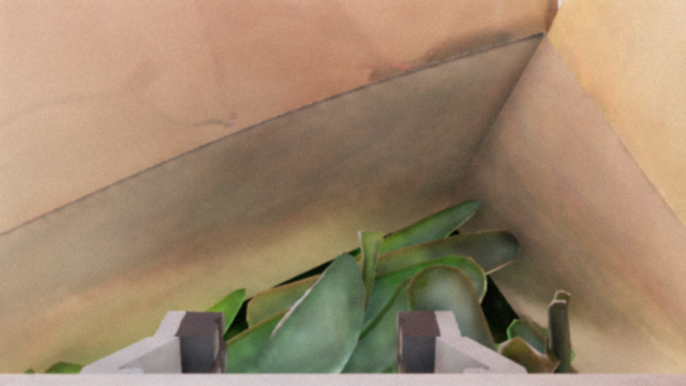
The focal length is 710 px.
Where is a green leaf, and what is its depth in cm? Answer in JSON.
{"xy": [323, 326], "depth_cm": 19.8}
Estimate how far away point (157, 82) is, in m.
0.162
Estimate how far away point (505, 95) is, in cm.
21.9
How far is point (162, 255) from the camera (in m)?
0.211
